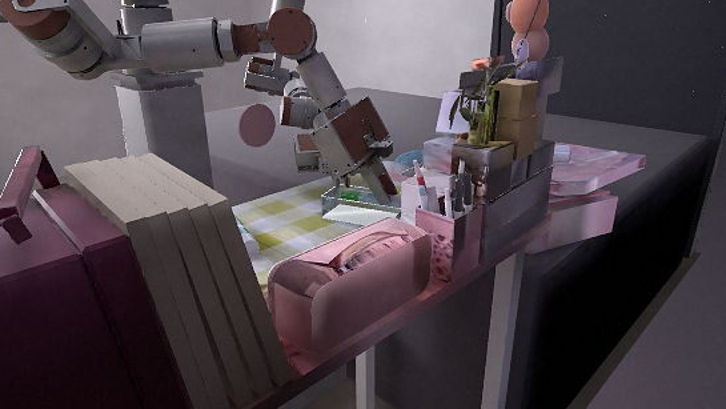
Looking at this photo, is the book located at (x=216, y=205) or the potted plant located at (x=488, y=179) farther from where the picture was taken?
the potted plant
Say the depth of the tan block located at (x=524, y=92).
700 mm
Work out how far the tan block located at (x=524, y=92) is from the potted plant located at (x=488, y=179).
130 mm
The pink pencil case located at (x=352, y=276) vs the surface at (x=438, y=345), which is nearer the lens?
the pink pencil case located at (x=352, y=276)
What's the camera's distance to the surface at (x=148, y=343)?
391 mm
